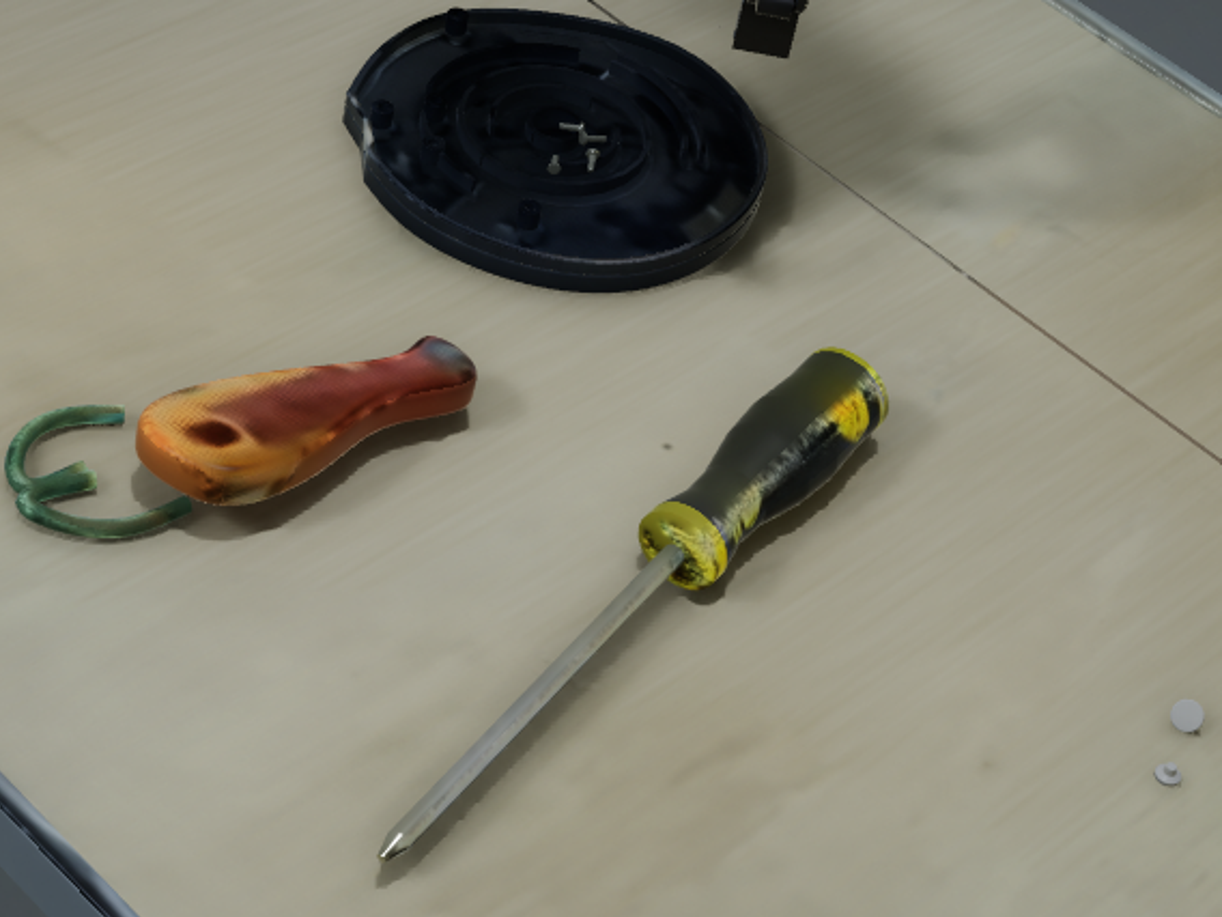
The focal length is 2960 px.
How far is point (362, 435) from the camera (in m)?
0.898
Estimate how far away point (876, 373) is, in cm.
93.3
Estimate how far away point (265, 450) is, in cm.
86.8
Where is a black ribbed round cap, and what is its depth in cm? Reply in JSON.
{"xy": [480, 162], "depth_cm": 101.0}
